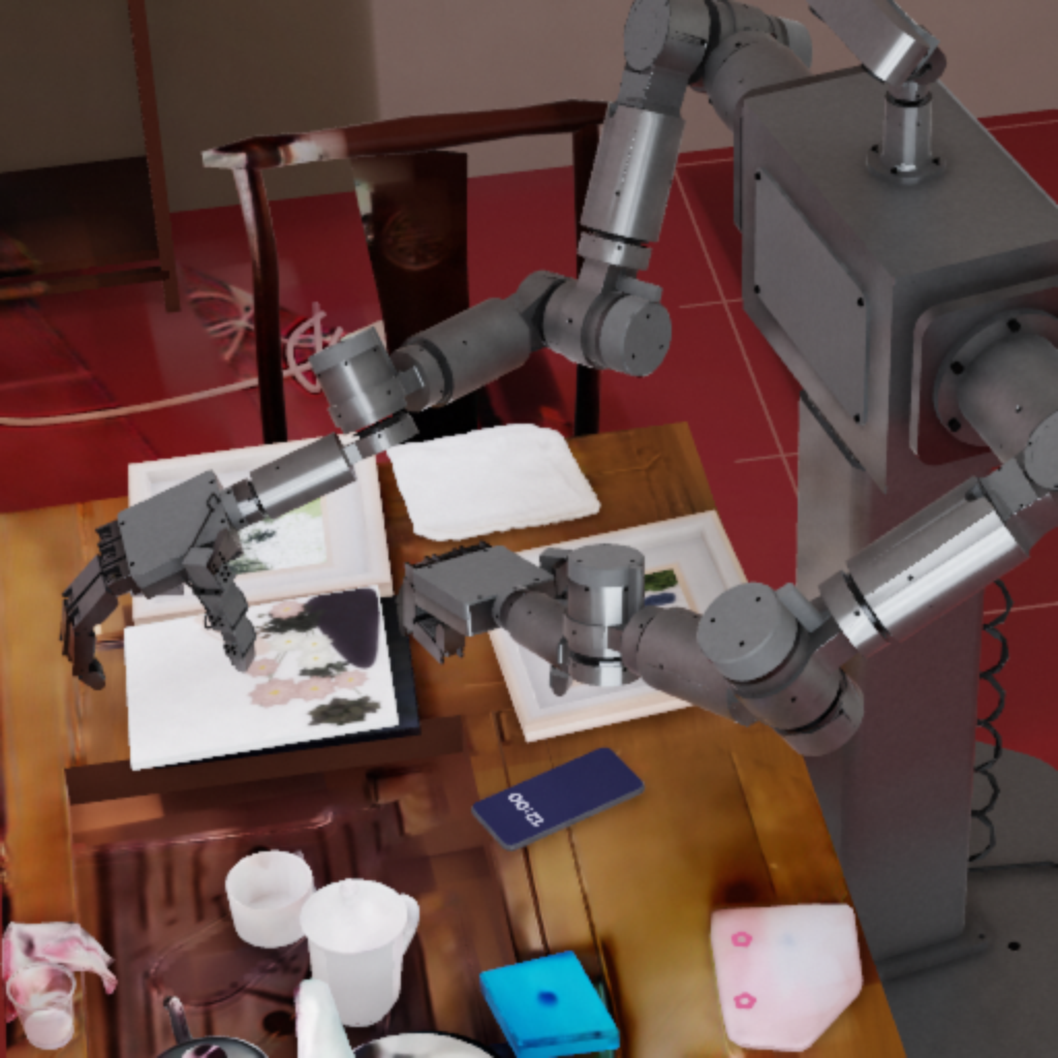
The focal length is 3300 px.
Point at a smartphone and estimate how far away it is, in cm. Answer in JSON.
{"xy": [577, 792], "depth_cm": 305.8}
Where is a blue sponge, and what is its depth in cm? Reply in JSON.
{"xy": [565, 1021], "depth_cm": 281.2}
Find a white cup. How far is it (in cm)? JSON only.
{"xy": [269, 916], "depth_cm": 295.9}
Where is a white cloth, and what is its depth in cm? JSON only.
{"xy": [530, 494], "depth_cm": 341.7}
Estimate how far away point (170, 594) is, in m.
3.162
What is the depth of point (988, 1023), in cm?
325.8
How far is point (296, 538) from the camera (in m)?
3.360
